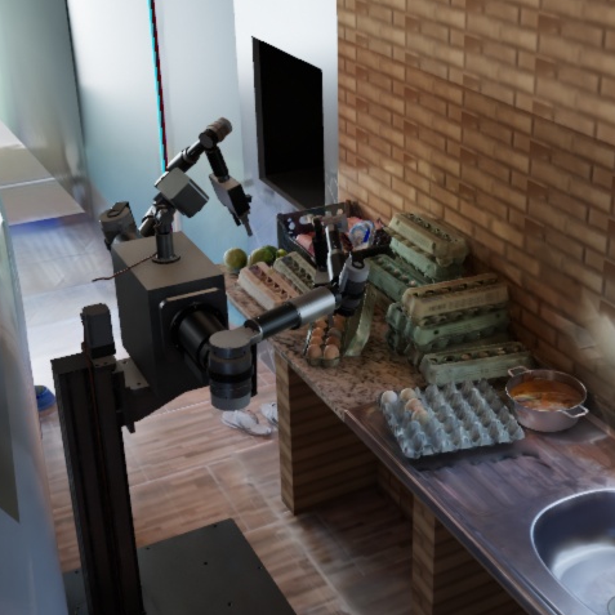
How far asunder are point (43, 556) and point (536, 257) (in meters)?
1.395

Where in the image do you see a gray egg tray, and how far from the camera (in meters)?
(472, 409), 2.524 meters

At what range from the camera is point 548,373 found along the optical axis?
259.5 centimetres

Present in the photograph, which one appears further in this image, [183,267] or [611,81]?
[183,267]

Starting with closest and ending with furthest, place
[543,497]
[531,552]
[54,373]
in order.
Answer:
1. [531,552]
2. [543,497]
3. [54,373]

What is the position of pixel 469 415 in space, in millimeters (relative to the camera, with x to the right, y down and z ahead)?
(396, 264, 2464)

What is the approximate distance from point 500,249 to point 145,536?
175.0cm

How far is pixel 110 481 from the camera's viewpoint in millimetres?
2521

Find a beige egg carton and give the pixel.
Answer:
(270, 297)

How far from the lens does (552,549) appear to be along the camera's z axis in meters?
2.246

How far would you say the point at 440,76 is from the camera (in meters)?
2.855

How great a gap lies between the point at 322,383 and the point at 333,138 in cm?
118.0

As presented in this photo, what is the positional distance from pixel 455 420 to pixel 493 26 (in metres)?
1.017

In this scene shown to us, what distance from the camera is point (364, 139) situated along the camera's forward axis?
11.038 feet

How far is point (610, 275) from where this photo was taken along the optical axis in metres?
2.375

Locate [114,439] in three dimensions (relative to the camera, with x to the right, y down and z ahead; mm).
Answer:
(-460, 312, 2473)

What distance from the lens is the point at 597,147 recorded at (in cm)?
231.3

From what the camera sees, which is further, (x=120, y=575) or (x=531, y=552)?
(x=120, y=575)

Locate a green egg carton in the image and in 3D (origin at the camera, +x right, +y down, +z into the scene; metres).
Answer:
(361, 329), at (0.147, 0.059, 2.735)

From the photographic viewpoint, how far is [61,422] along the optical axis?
248.9 centimetres
